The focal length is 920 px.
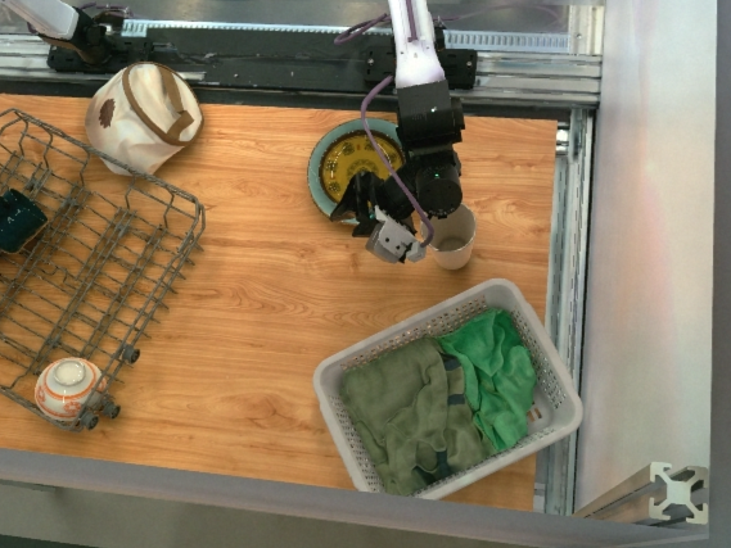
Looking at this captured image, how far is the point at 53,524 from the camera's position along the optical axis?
226.6cm

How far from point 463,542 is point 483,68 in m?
1.103

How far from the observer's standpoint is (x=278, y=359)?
152.0 centimetres

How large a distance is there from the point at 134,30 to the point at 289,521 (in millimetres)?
1176

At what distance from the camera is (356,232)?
4.411 feet

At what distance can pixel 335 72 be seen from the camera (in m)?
1.666

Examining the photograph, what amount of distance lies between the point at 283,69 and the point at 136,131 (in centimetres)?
30.0

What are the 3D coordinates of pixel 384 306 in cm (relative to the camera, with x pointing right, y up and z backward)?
(3.2, -5.3, -152.3)

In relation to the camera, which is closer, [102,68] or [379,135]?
[379,135]

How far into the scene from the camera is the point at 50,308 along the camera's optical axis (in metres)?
1.606

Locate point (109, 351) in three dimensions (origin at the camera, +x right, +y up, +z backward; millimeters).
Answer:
(-437, -132, -1567)

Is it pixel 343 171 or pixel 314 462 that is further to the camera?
pixel 343 171

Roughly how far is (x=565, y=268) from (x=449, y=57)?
0.429 m

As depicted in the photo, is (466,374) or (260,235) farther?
(260,235)

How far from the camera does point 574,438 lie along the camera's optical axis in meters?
1.460

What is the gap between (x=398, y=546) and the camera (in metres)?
2.137

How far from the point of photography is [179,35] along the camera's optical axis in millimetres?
1733

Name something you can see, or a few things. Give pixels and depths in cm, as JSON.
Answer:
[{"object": "olive green cloth", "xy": [406, 445], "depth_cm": 139.2}, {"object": "dark green mug", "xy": [4, 221], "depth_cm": 155.9}, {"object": "bright green cloth", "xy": [511, 389], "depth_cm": 141.1}, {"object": "grey dish rack", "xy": [91, 422], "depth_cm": 144.0}, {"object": "white basket", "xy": [508, 293], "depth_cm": 140.8}, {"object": "teal plate", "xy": [351, 125], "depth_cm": 159.6}]
